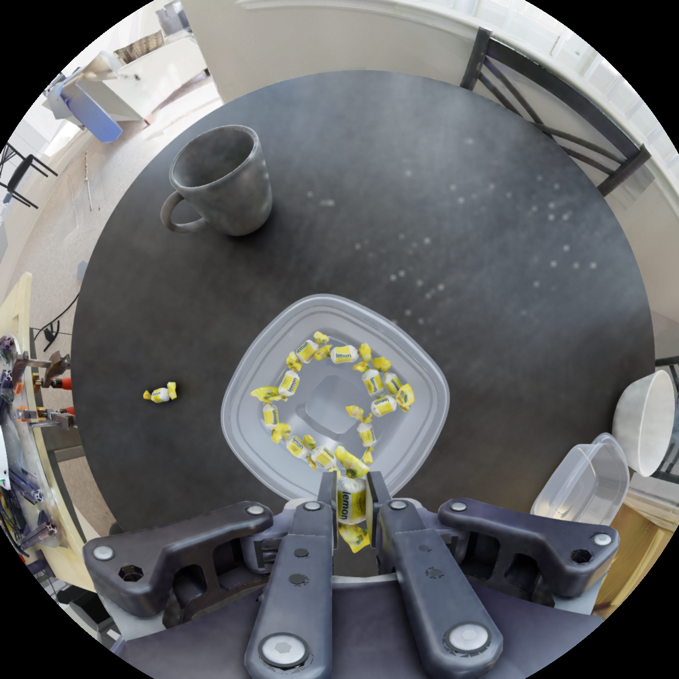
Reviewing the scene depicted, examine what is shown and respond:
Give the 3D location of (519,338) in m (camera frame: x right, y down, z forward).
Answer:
(0.213, -0.001, 0.265)

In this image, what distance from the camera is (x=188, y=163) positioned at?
0.661 ft

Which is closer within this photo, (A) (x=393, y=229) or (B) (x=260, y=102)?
(A) (x=393, y=229)

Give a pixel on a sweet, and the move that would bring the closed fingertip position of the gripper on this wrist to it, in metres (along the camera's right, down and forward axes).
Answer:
[262,395], offset (-0.078, -0.020, 0.125)

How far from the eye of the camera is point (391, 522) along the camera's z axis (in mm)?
62

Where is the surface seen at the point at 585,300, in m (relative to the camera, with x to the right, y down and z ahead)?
(0.364, -0.058, 0.271)

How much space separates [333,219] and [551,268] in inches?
11.94

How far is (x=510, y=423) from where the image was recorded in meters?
0.253

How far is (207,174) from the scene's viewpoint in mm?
234

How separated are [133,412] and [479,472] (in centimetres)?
42.1

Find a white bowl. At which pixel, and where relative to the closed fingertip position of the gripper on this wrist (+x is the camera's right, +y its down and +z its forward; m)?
[625, 418], offset (0.395, 0.038, 0.091)

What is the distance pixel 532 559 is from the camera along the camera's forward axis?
45mm

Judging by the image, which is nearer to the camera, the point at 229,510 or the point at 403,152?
the point at 229,510

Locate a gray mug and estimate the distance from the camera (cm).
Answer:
(211, 183), 17.6 cm

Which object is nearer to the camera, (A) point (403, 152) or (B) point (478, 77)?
(A) point (403, 152)

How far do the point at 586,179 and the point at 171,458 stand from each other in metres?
0.854

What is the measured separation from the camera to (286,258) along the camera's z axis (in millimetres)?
279

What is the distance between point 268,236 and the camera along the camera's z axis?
283 mm

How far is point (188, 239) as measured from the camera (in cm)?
28.6

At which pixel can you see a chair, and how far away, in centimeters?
(468,80), 34.0 centimeters

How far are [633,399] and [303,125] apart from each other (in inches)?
24.72
